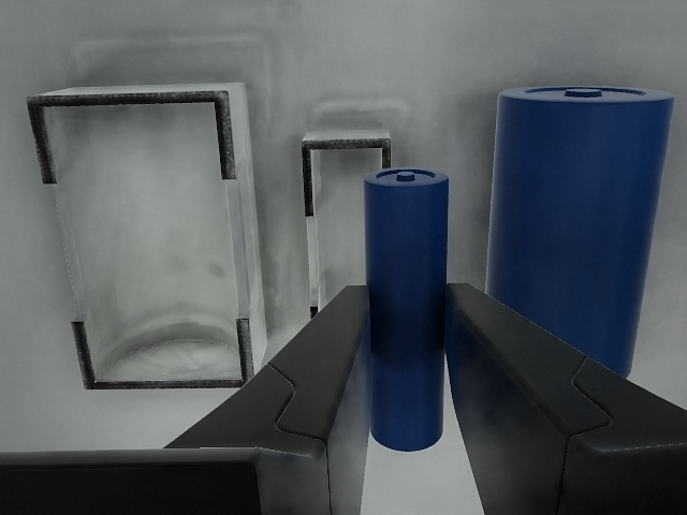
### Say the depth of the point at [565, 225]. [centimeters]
11.5 centimeters or so.

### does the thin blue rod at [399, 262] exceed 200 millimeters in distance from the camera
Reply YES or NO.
NO

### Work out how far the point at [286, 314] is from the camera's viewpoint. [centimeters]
15.8 centimeters.

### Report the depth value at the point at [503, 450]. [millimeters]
Somewhere near 77 millimeters.

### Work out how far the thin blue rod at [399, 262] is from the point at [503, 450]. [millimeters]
~34 millimeters

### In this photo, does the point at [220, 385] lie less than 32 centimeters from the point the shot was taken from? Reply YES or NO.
YES

